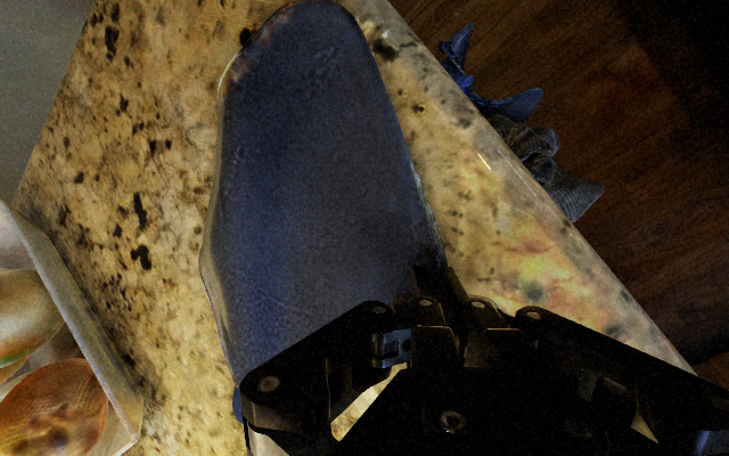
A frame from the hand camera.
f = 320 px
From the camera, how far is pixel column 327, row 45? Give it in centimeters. 17.5 cm.
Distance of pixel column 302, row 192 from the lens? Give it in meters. 0.197 m.
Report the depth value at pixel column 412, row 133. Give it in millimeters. 168 mm.
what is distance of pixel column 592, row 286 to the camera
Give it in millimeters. 147 mm.
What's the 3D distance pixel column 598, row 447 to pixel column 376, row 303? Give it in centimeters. 7.4 cm.
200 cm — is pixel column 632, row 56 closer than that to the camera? Yep.
